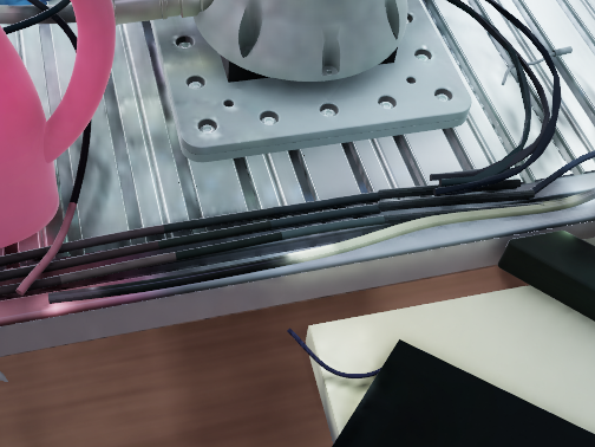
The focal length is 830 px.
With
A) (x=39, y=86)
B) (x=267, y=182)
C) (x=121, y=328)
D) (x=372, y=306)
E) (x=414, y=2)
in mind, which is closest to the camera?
(x=121, y=328)

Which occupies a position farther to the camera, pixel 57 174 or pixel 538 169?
pixel 538 169

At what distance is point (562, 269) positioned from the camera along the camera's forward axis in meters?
0.55

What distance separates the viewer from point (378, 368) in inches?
20.85

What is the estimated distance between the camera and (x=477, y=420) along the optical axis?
1.665 feet

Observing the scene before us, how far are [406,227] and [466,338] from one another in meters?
0.08

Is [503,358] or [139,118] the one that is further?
[139,118]

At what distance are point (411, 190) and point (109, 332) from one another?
225 mm

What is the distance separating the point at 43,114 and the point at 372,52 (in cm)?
23.7

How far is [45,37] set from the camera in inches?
26.23

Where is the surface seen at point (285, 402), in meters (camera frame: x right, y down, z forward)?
(-0.019, 0.280, 1.288)

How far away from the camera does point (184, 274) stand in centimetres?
52.1

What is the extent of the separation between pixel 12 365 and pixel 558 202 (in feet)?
3.20

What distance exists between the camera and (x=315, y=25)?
564 millimetres

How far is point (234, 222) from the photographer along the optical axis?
552 mm

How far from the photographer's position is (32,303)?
1.652 ft

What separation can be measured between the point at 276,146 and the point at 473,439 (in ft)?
0.79

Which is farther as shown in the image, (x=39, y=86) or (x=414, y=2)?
(x=414, y=2)

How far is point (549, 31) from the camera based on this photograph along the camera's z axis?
70.4 cm

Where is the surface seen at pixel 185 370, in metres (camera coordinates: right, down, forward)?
(-0.177, 0.233, 1.307)

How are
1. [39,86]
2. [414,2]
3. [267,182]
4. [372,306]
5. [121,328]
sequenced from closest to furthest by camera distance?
[121,328] < [267,182] < [39,86] < [414,2] < [372,306]

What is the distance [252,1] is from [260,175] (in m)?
0.12

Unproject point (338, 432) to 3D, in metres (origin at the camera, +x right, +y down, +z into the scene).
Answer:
(0.025, 0.127, 0.502)
